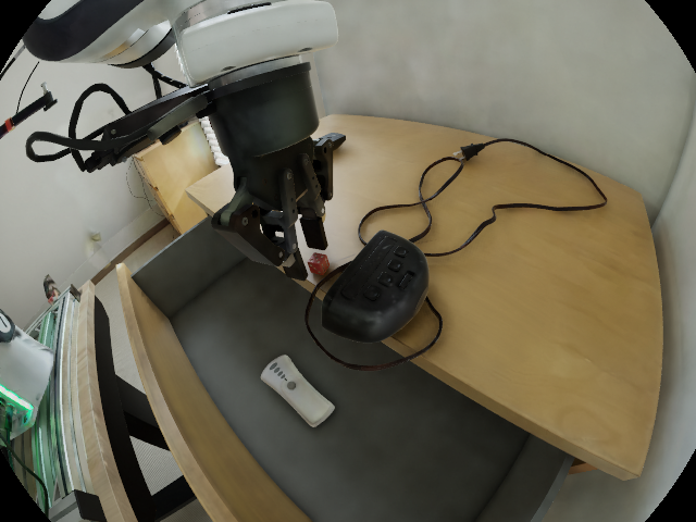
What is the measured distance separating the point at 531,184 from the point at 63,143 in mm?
483

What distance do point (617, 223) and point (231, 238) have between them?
455 mm

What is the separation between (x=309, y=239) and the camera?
0.27m

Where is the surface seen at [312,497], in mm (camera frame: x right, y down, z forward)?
(-50, 333, 280)

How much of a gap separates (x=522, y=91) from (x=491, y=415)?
0.58 m

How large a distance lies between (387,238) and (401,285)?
50 millimetres

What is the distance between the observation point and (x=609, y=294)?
18.0 centimetres

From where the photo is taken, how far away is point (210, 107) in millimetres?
127

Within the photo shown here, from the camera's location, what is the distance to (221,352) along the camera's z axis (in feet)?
1.57

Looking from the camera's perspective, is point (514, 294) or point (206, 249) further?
point (206, 249)

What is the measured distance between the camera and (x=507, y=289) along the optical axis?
0.704 feet

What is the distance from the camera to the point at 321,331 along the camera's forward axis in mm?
488

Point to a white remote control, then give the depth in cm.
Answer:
(285, 386), 38.4 cm

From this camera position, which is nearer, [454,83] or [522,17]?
[522,17]

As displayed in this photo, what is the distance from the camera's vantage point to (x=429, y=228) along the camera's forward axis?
0.28 m

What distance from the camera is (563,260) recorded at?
8.76 inches

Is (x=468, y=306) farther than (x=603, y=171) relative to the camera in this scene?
No

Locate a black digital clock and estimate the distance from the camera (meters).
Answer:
(364, 306), 0.184 meters

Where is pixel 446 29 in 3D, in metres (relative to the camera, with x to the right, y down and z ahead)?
(0.202, -0.475, 0.392)
